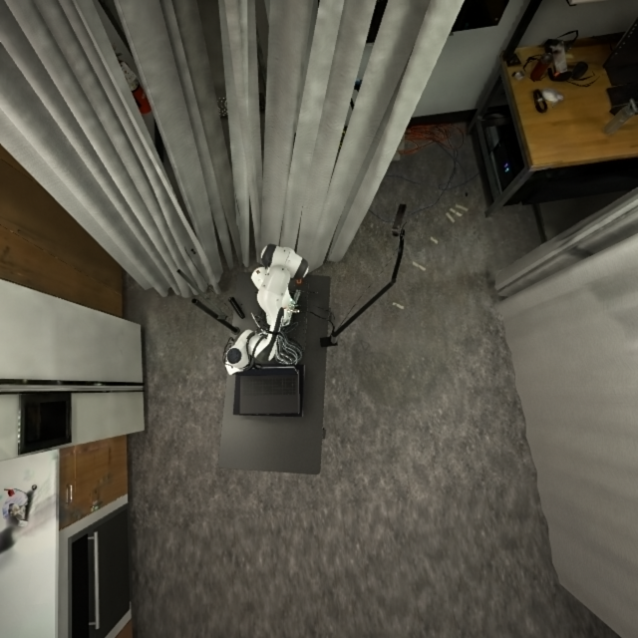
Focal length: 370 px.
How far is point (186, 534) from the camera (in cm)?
286.5
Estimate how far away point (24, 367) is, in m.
1.833
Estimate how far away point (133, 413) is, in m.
2.778
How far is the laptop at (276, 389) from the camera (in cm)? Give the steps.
True size ≈ 34.1 cm
Edge pixels: (239, 391), (298, 389)
Size in the image = √((298 - 239)² + (391 - 389)²) = 59 px
Depth = focal length · true size / size in the image = 370 · 34.1 / 59 = 213.8 cm
